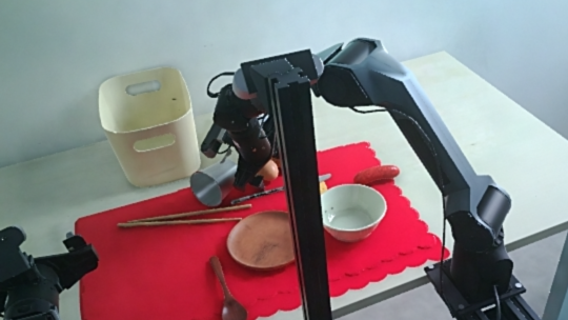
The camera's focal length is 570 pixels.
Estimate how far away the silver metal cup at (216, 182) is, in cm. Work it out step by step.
Physical span ≈ 7.0 cm
Opposite edges: (209, 166), (223, 198)
Span in pixels = √((223 − 209)² + (198 − 166)²) = 35 px
Distance from the camera = focal length × physical span / span in pixels = 570 × 7.0 / 35 = 114.0 cm
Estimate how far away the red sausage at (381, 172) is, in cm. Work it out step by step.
Physical span ≈ 9.6 cm
Opposite edges: (353, 179), (399, 168)
Span in pixels = √((399 − 353)² + (179 − 168)²) = 47 px
Distance from the camera = focal length × physical span / span in pixels = 570 × 9.6 / 47 = 116.4 cm
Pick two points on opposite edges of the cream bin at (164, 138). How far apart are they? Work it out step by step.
Physical span ≈ 16.7 cm
Opposite edges: (106, 136), (193, 119)
Span in pixels = √((193 − 106)² + (136 − 119)²) = 89 px
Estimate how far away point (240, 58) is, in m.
1.348
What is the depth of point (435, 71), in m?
1.493
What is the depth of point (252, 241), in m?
1.036
